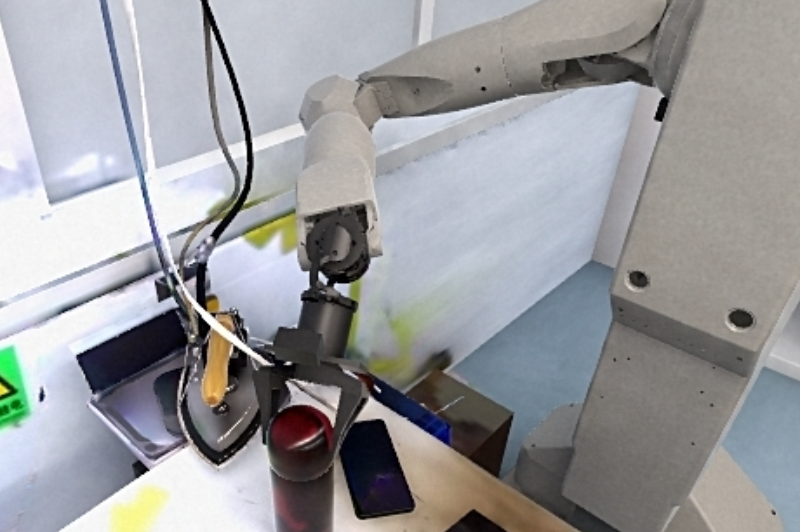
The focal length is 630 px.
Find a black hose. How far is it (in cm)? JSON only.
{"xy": [207, 244], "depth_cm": 91.0}
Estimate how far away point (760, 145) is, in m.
0.652
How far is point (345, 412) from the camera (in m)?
0.626
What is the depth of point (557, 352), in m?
2.248
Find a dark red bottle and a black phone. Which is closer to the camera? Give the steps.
Dark red bottle: at (313, 489), depth ~ 64.8 cm
Black phone: at (381, 477), depth ~ 82.8 cm
Depths: 64.8 < 82.8
Closer to the camera: dark red bottle
